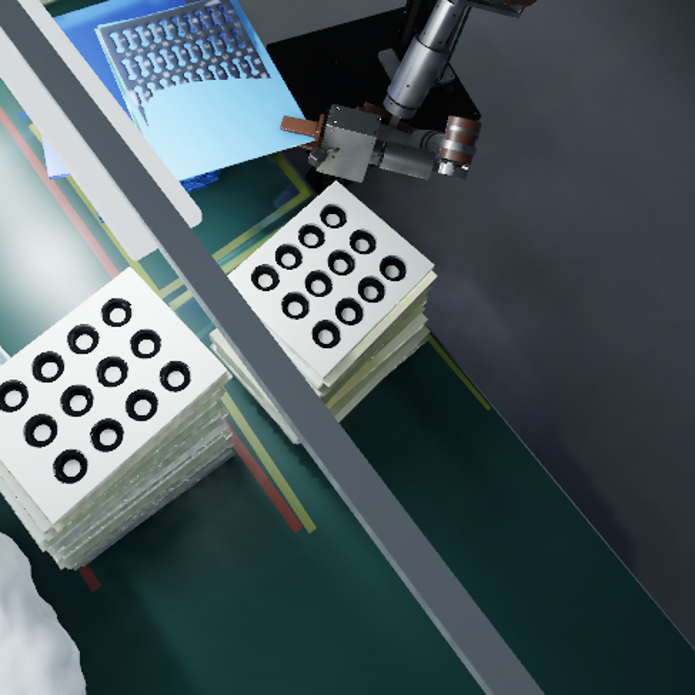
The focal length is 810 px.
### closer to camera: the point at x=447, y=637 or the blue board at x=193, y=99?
the point at x=447, y=637

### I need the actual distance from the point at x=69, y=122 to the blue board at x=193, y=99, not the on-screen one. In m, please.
0.48 meters

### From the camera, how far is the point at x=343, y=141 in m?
1.28 meters

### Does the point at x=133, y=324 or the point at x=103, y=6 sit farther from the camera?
the point at x=103, y=6

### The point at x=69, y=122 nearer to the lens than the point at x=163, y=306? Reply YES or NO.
YES

